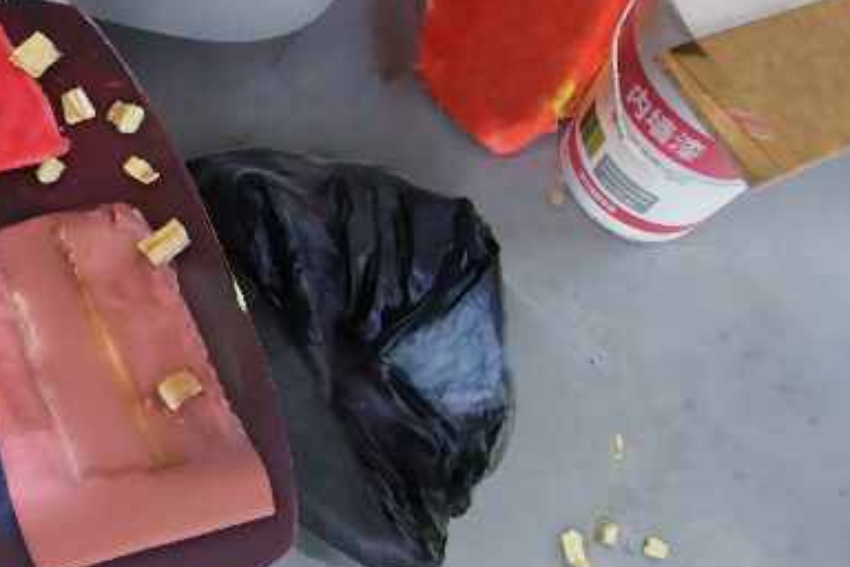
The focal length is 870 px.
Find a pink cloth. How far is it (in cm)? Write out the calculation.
Pixel: (96, 481)
Opposite edges: (49, 212), (157, 544)
Apparent size = sqrt((157 - 49)^2 + (544 - 212)^2) = 349 px
True size ≈ 24.8 cm
Depth = focal length * true size / apparent size = 870 * 24.8 / 349 = 61.8 cm
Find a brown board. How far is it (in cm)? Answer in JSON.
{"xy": [806, 98], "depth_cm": 98.4}
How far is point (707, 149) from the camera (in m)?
1.10
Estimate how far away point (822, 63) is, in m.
1.01
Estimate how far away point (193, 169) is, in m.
1.04
